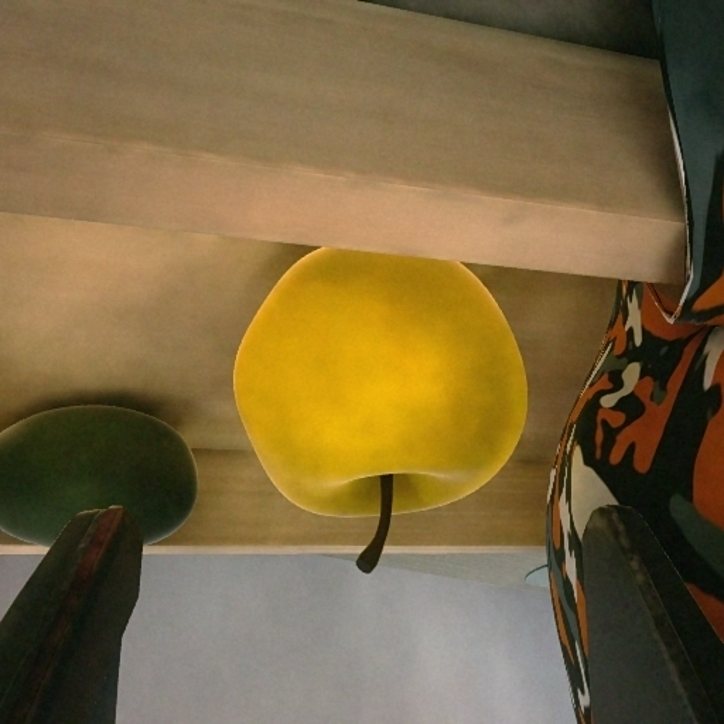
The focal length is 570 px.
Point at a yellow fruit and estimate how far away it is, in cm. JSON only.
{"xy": [398, 422], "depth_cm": 11.9}
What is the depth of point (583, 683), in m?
0.205
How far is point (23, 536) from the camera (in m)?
0.217
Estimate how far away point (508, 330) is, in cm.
14.3
